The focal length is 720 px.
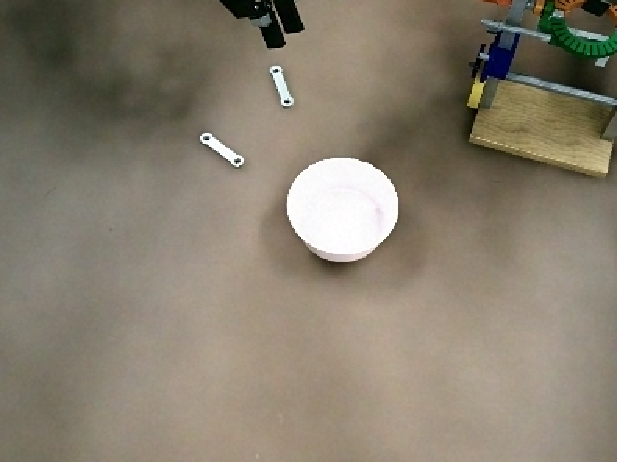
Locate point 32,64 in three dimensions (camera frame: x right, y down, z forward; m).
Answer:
(-0.367, -0.221, 0.944)

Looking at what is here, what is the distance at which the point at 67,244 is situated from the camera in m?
0.820

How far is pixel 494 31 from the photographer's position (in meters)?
0.811

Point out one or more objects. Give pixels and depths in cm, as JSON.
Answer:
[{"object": "link", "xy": [235, 156], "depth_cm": 86.5}, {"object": "bowl", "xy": [320, 209], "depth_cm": 83.4}]

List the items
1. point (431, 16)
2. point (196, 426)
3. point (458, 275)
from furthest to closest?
1. point (431, 16)
2. point (458, 275)
3. point (196, 426)

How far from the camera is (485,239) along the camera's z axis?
81.9 centimetres

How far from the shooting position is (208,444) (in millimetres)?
717

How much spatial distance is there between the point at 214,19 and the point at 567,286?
1.857 feet

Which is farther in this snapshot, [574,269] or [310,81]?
[310,81]

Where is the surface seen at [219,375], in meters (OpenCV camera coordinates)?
(-0.092, 0.149, 0.749)

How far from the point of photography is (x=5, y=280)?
0.800 meters

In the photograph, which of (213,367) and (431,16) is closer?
(213,367)

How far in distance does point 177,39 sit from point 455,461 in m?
0.627

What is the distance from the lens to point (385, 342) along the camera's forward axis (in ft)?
2.506

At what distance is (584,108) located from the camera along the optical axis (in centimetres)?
88.2

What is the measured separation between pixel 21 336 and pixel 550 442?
55.3 cm

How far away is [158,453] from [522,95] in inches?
23.18

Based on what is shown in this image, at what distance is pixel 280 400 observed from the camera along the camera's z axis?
736 millimetres
